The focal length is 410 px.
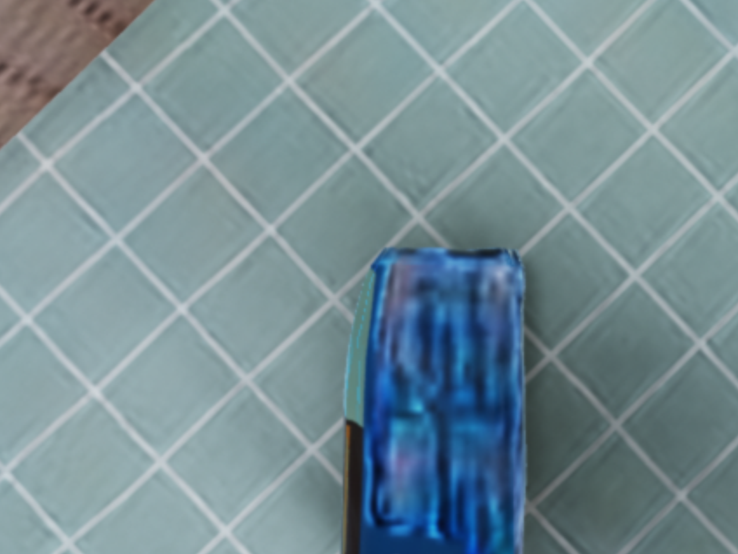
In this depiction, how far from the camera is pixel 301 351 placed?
6.94 inches

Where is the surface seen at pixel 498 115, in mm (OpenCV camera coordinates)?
(57, -66, 158)

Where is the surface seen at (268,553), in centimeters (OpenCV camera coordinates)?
(-3.2, 10.9, 17.6)

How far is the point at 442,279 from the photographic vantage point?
4.88 inches

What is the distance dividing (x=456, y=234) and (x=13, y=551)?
0.215 metres

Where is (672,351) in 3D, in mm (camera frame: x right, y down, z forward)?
(123, 30, 134)

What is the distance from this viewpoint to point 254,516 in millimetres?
178

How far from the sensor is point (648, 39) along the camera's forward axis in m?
0.142

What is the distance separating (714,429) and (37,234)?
28.3 centimetres

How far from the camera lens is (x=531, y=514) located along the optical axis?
147 mm

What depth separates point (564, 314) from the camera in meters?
0.147

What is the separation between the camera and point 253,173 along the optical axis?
0.607 ft

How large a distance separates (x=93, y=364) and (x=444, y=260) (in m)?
0.152

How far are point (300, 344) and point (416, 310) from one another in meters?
0.068

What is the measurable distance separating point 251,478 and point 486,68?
0.623 feet

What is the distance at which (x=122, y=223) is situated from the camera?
0.199 metres

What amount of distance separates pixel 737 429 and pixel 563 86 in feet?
0.512

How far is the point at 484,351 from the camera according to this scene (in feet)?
0.381
